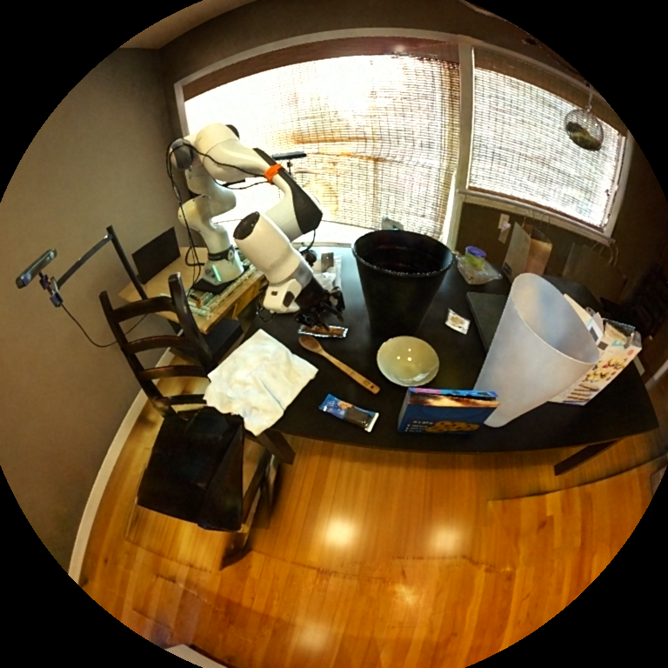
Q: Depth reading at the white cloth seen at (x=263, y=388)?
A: 0.621 metres
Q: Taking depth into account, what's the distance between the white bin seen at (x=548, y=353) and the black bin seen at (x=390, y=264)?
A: 0.565 metres
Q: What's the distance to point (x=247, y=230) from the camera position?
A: 0.396 metres
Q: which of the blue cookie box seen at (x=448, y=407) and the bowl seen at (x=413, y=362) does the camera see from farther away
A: the bowl
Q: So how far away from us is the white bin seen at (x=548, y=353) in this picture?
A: 0.292 metres
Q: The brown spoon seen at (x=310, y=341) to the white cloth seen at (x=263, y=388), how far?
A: 0.217 metres
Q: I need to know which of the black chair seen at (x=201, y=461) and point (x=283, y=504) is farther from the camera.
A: point (x=283, y=504)
